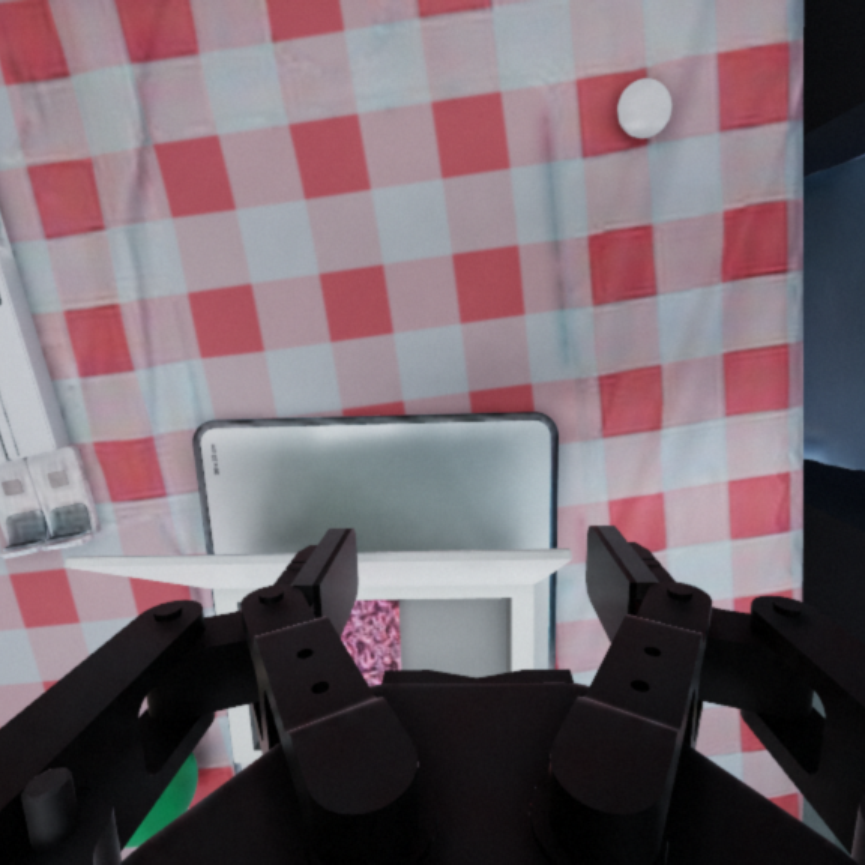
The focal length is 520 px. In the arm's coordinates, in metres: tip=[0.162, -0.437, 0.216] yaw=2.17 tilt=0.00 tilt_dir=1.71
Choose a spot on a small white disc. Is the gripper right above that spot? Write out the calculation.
Small white disc: at (649, 102)
Where the gripper would land: (465, 435)
Offset right in the image ~ 0.101 m
Offset up in the image ~ 0.184 m
Image right, in the arm's axes = (cos(yaw), sin(yaw)) = (cos(2.17), sin(2.17)) = (-0.564, 0.826)
Image up, in the arm's axes = (-sin(yaw), cos(yaw)) = (-0.826, -0.564)
Move = offset right * image right + offset up * image up = 0.101 * (-0.564, 0.826) + 0.184 * (-0.826, -0.564) = (-0.209, -0.020) m
New position = tip + move = (0.162, -0.437) + (-0.209, -0.020) = (-0.047, -0.457) m
Distance to move = sqrt((-0.209)**2 + (-0.020)**2) = 0.210 m
Lined up (within 0.02 m)? 0.210 >= 0.02, so no
